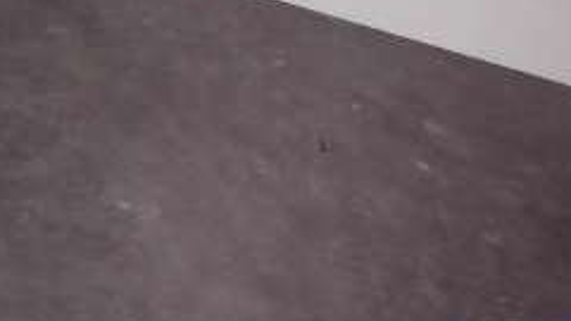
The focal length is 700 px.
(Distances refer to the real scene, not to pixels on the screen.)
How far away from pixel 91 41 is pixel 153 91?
2.87 inches

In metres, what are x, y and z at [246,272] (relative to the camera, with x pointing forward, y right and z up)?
(0.346, -0.020, -0.056)

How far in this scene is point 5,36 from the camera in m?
0.472

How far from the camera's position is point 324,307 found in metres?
0.341

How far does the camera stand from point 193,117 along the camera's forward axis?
45.7 centimetres

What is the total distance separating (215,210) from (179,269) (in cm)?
5.6

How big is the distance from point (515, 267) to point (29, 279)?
0.918ft

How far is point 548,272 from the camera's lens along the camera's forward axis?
430 millimetres

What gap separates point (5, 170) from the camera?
355 millimetres

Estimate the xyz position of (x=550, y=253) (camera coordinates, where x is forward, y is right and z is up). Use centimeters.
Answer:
(44.9, 16.9, -6.0)

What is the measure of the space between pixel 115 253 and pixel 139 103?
0.148m

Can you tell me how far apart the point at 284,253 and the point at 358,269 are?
0.042 meters

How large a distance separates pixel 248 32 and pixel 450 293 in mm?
314

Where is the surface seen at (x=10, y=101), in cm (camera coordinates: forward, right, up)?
(40.9, -16.3, 3.5)

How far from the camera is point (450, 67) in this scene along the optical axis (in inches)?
26.76

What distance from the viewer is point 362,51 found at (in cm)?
64.8

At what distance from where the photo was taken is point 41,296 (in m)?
0.293

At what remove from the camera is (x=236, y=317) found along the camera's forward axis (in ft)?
1.041
